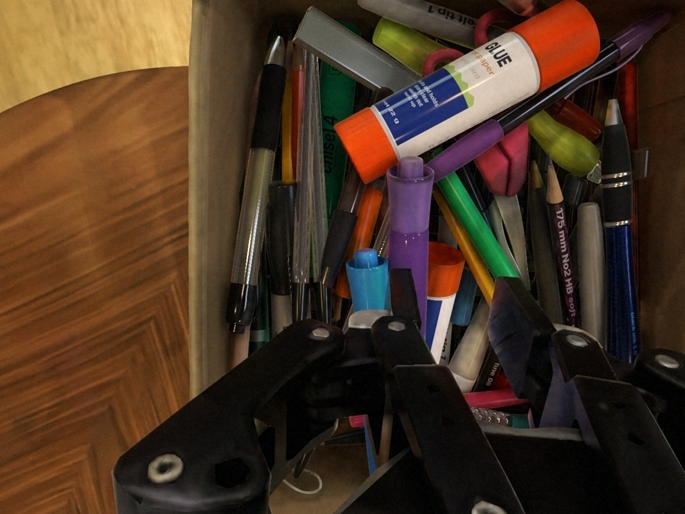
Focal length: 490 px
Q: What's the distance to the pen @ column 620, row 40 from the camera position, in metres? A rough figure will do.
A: Measured from the camera, the pen @ column 620, row 40 is 0.21 m away.
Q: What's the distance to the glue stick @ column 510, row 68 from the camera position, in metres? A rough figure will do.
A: Measured from the camera, the glue stick @ column 510, row 68 is 0.19 m away.
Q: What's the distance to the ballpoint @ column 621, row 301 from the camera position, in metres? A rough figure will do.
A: Measured from the camera, the ballpoint @ column 621, row 301 is 0.21 m away.
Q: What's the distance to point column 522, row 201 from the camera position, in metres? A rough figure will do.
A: Measured from the camera, point column 522, row 201 is 0.25 m away.
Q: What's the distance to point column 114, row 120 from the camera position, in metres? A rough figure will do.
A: Measured from the camera, point column 114, row 120 is 0.27 m away.
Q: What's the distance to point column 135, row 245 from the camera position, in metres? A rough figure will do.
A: Measured from the camera, point column 135, row 245 is 0.28 m away.
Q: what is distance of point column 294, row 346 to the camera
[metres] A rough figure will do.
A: In this image, the depth of point column 294, row 346 is roughly 0.11 m.
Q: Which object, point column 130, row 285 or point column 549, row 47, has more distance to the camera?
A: Of point column 130, row 285 and point column 549, row 47, the one sitting further away is point column 130, row 285.
